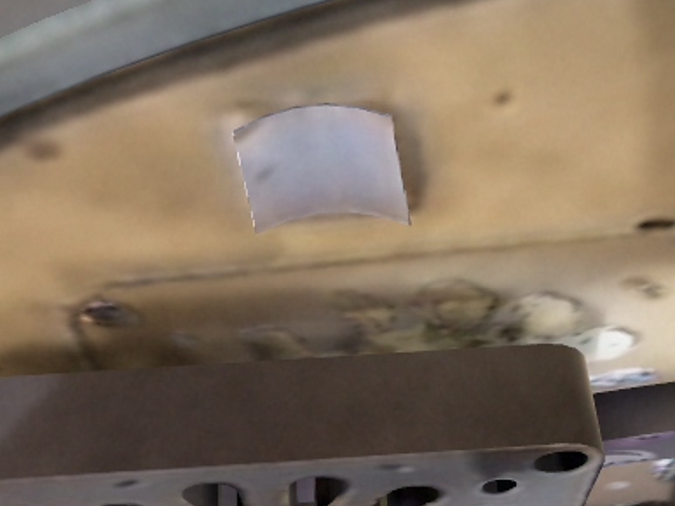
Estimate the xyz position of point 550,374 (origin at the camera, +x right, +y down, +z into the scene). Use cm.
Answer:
(2.3, 1.3, 11.9)

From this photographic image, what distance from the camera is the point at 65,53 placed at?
0.292ft

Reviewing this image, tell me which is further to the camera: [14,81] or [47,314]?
[47,314]

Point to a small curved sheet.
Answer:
[274,168]

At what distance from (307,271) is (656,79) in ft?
0.139

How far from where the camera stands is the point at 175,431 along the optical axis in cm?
11.7

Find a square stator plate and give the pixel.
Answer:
(370, 426)

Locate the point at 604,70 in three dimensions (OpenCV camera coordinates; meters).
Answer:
(0.023, -0.016, 0.096)

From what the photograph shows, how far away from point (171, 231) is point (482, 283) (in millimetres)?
36

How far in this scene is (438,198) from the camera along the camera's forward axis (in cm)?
11.0

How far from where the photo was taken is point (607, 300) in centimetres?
12.9

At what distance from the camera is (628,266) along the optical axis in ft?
0.402

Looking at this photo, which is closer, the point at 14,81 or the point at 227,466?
the point at 14,81

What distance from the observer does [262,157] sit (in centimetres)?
10.0

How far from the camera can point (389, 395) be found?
0.388ft

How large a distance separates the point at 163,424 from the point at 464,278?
3.7 centimetres

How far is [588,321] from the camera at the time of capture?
133mm
